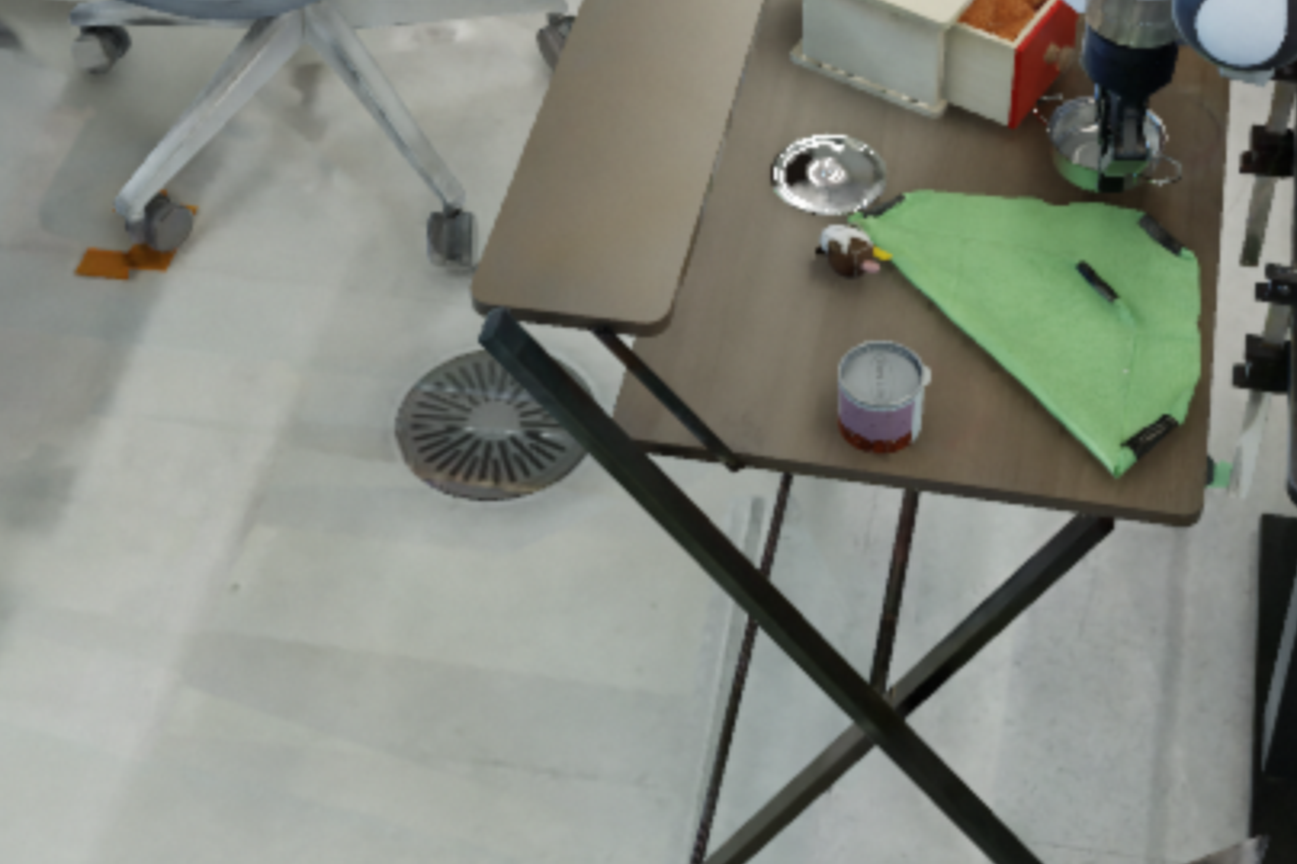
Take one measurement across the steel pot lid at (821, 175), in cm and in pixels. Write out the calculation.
True size: about 9.6 cm
Edge pixels: (771, 175), (886, 175)
Size in the image = 886 - 771 = 115 px
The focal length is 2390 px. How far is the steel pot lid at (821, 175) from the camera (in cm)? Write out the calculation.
Depth = focal length * true size / size in the image = 2390 * 9.6 / 115 = 199.5 cm
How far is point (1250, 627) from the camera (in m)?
2.552
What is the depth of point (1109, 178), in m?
1.947
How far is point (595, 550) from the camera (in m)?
2.593
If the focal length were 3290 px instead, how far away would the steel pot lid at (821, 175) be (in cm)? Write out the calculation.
Depth = focal length * true size / size in the image = 3290 * 9.6 / 115 = 274.6 cm
